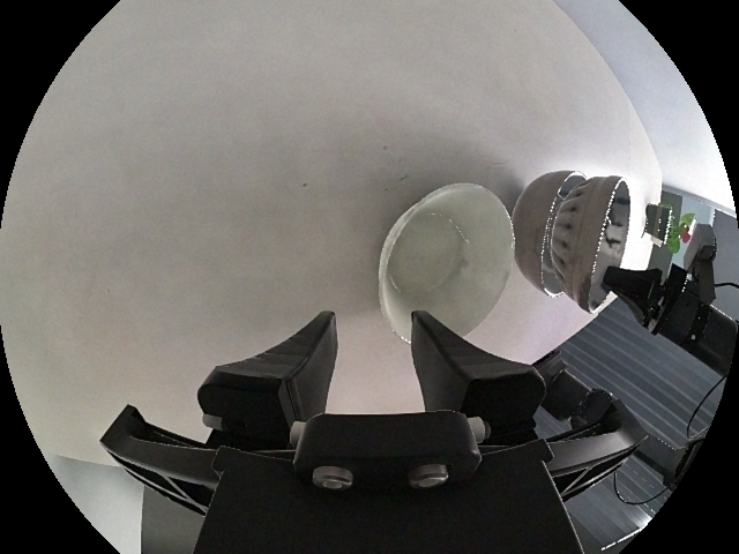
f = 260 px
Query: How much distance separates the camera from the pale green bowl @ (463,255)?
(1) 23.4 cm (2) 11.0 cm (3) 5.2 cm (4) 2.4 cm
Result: 1
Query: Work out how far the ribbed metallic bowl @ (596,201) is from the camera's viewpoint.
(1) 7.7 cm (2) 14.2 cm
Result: 2
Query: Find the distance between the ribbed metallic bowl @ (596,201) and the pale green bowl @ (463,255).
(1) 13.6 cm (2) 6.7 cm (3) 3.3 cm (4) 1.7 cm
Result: 1
